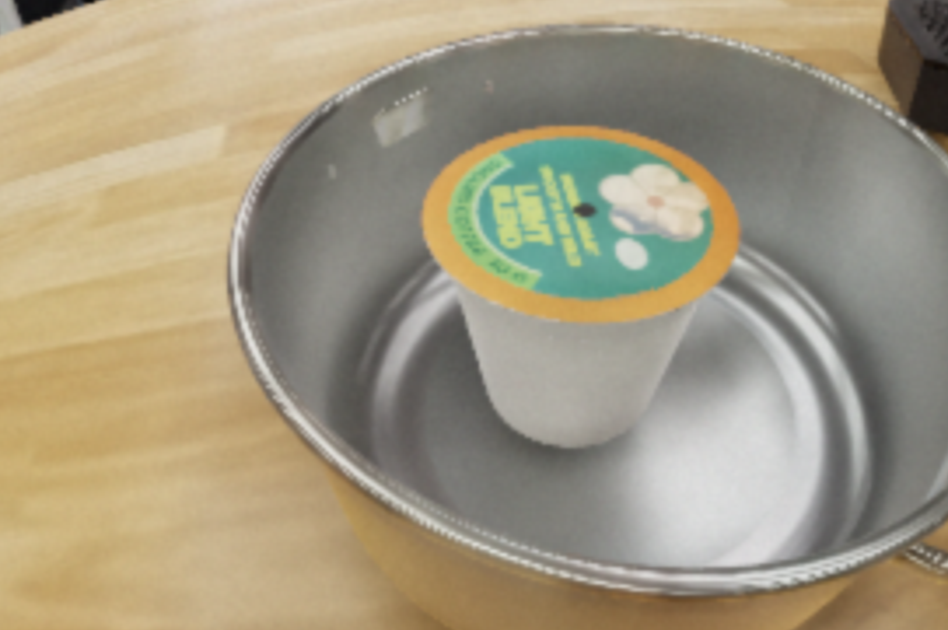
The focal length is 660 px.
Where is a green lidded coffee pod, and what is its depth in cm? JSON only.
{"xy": [606, 285], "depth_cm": 8.8}
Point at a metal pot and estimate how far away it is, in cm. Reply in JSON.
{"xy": [557, 568], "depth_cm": 5.1}
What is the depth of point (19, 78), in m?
0.342
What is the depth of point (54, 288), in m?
0.181
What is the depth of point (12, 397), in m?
0.151
